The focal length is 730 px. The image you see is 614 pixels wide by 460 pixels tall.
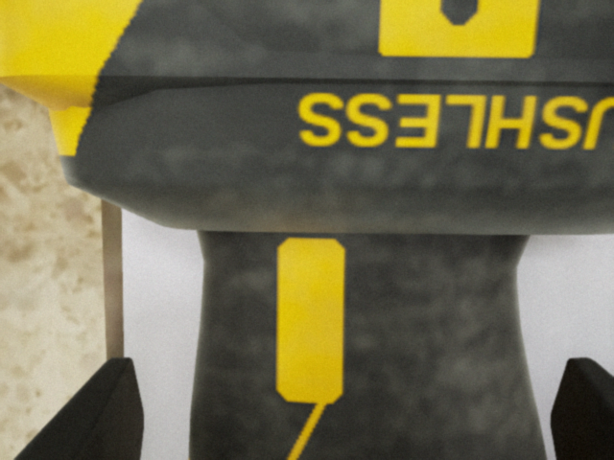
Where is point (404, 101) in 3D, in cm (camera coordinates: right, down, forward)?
(0.9, -1.1, 6.5)

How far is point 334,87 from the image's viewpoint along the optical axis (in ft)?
0.211

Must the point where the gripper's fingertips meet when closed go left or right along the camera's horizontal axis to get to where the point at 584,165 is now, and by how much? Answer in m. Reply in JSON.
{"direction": "right", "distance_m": 0.020}

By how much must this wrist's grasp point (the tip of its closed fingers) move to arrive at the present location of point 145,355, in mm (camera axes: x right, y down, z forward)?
(-39, 3, 46)

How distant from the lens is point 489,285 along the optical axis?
0.084 meters

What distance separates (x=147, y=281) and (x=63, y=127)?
8.2 cm

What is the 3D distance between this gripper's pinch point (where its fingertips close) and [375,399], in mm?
25

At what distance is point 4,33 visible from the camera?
6.4 centimetres

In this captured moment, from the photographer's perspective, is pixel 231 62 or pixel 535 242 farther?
pixel 535 242

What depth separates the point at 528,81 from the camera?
0.210 feet

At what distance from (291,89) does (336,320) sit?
28 millimetres

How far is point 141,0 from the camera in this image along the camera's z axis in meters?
0.062

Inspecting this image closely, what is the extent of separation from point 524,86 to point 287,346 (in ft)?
0.123

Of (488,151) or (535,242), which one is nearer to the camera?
(488,151)

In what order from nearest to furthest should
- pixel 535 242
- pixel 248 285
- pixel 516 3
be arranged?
pixel 516 3 < pixel 248 285 < pixel 535 242

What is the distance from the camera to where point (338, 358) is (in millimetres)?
81

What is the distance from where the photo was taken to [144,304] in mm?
150

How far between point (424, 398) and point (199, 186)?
0.035 meters

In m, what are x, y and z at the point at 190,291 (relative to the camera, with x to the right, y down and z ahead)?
(-0.024, 0.013, 0.149)

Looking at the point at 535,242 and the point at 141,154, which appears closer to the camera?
the point at 141,154

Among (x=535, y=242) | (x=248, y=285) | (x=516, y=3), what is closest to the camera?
(x=516, y=3)

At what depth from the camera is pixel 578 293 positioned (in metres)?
0.141

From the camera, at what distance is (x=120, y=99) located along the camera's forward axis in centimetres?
6.6

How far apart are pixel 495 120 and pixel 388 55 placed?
0.011m

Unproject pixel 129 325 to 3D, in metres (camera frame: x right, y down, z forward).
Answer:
(-0.036, 0.020, 0.151)

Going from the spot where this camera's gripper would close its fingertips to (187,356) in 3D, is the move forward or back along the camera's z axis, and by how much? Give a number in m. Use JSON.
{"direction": "forward", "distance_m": 0.045}
